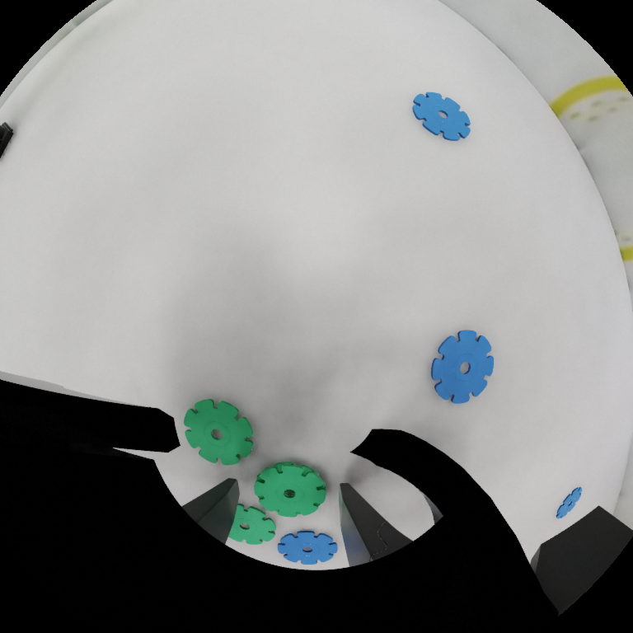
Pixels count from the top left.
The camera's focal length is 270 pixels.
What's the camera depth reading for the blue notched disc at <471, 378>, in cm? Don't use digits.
Ten centimetres.
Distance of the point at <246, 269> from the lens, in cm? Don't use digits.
Ten centimetres.
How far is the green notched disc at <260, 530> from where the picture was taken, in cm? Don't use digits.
Eleven centimetres.
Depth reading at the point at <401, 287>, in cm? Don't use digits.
Ten centimetres.
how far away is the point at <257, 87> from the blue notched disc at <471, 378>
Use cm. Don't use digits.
Seventeen centimetres.
